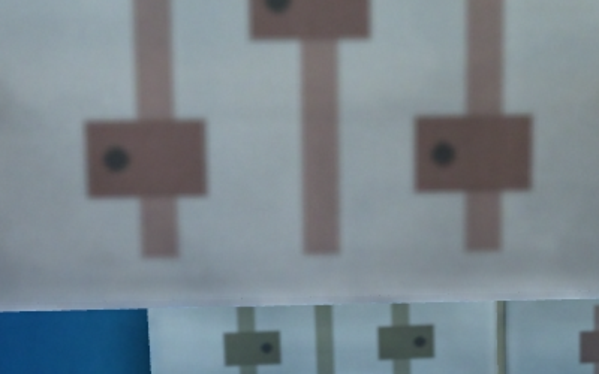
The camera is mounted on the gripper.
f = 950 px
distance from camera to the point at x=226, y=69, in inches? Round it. 3in
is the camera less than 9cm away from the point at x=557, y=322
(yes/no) no
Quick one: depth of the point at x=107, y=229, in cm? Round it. 8cm
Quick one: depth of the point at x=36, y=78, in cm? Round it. 8cm
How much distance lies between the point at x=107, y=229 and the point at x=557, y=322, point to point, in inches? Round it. 5in
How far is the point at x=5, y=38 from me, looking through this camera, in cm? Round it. 8cm
